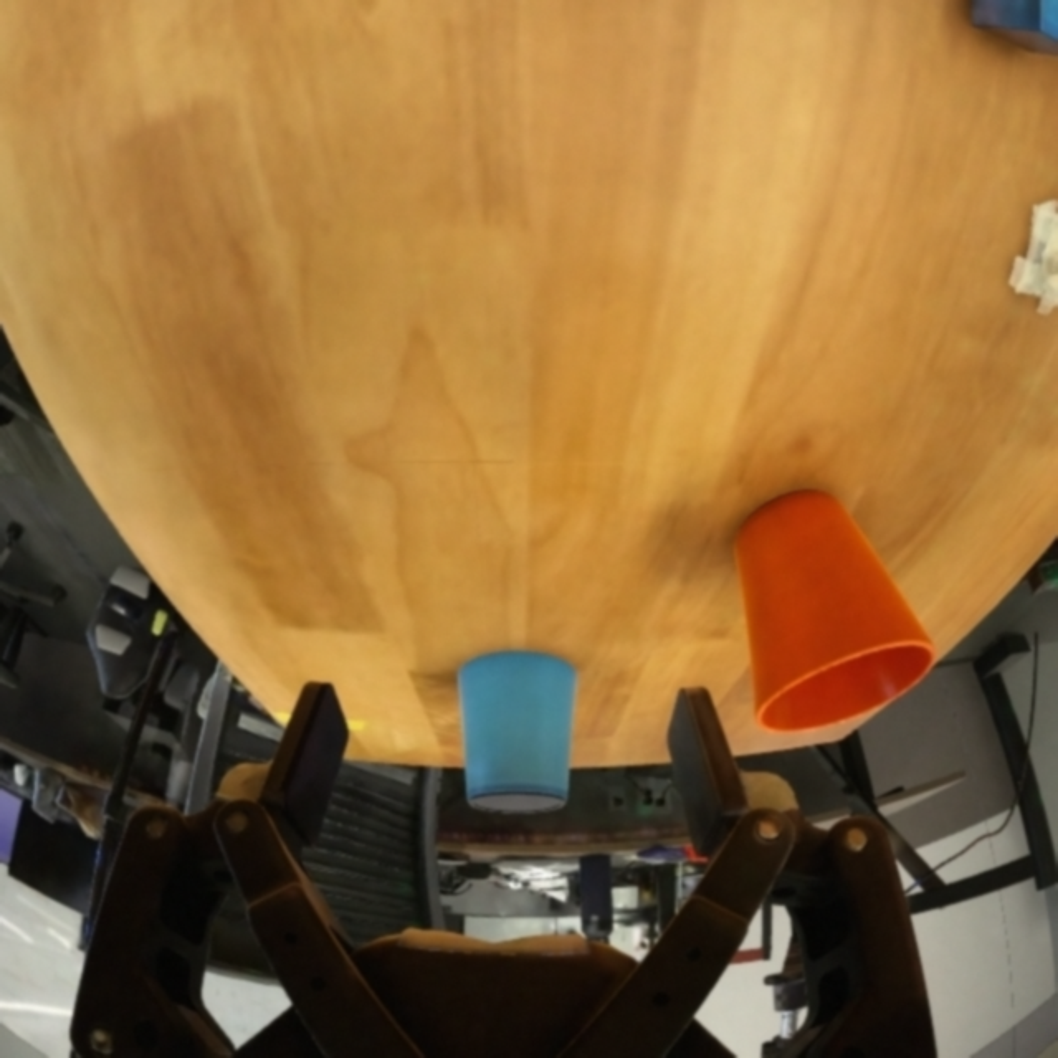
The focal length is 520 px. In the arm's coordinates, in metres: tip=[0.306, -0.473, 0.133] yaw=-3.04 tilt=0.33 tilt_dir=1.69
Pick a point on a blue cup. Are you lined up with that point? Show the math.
Blue cup: pixel (539, 724)
Going straight down, the gripper lands at: (511, 460)
Error right in the image ≈ 0.013 m
Error up in the image ≈ -0.152 m
Image right, in the arm's axes = (cos(yaw), sin(yaw)) = (cos(-3.04), sin(-3.04)) = (-0.995, -0.101)
Image up, in the arm's axes = (-sin(yaw), cos(yaw)) = (0.101, -0.995)
Move = error right × image right + error up × image up = 0.013 × (-0.995, -0.101) + (-0.152) × (0.101, -0.995) = (-0.028, 0.150) m
New position = tip + move = (0.306, -0.473) + (-0.028, 0.150) = (0.278, -0.323) m
Distance to move = √((-0.028)² + 0.150²) = 0.153 m
Lined up (within 0.02 m)? 0.153 ≥ 0.02, so no
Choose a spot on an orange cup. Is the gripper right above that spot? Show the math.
Orange cup: pixel (804, 652)
Going straight down, the gripper lands at: (511, 460)
Error right in the image ≈ 0.100 m
Error up in the image ≈ -0.017 m
Image right, in the arm's axes = (cos(yaw), sin(yaw)) = (cos(-3.04), sin(-3.04)) = (-0.995, -0.101)
Image up, in the arm's axes = (-sin(yaw), cos(yaw)) = (0.101, -0.995)
Move = error right × image right + error up × image up = 0.100 × (-0.995, -0.101) + (-0.017) × (0.101, -0.995) = (-0.101, 0.007) m
New position = tip + move = (0.306, -0.473) + (-0.101, 0.007) = (0.205, -0.466) m
Distance to move = √((-0.101)² + 0.007²) = 0.101 m
Lined up (within 0.02 m)? 0.101 ≥ 0.02, so no
